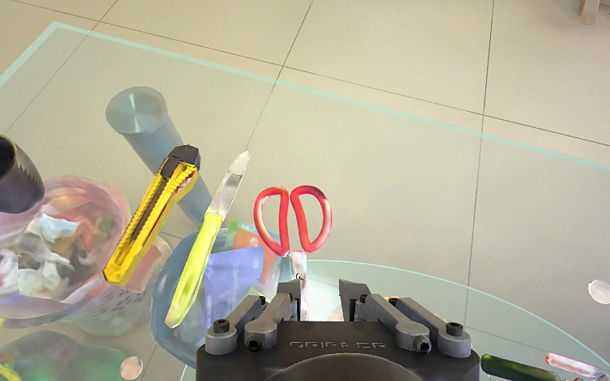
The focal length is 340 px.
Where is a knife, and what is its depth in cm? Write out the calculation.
Location: (189, 293)
Opposite edges: (172, 327), (239, 153)
Apparent span = √((239 - 172)² + (327 - 153)²) = 186 px
True span ≈ 18.0 cm
Depth = focal length × true span / apparent span = 340 × 18.0 / 186 = 32.9 cm
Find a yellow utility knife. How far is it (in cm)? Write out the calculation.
Location: (163, 197)
Opposite edges: (116, 285), (193, 146)
Apparent span = √((193 - 116)² + (285 - 146)²) = 159 px
True span ≈ 14.8 cm
Depth = focal length × true span / apparent span = 340 × 14.8 / 159 = 31.6 cm
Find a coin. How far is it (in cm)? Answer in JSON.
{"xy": [134, 365], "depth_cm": 28.1}
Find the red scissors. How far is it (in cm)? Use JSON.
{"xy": [299, 264], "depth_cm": 31.8}
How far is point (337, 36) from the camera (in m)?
1.072
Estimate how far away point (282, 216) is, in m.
0.334
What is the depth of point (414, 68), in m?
1.021
